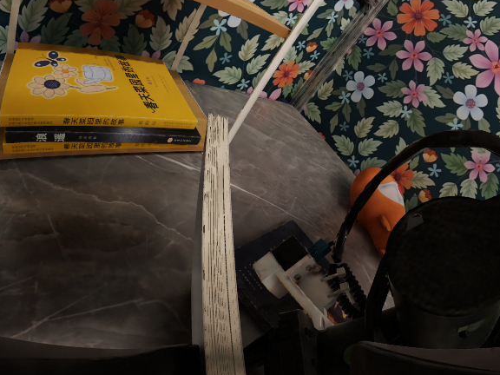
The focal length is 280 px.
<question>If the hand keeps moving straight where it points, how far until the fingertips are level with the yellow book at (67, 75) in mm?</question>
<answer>125 millimetres</answer>
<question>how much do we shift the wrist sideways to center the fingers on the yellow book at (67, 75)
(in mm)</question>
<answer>Left by 215 millimetres</answer>
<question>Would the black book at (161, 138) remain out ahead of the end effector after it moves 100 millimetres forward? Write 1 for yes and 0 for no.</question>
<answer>1</answer>
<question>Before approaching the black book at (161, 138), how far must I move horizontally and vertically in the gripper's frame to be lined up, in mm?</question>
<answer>Left by 119 millimetres, then up by 120 millimetres</answer>
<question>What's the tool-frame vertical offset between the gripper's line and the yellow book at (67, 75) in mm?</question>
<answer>Up by 177 millimetres</answer>
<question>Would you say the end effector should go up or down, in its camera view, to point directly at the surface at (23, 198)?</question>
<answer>Up</answer>
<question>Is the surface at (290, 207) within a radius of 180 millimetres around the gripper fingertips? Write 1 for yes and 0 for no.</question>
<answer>0</answer>
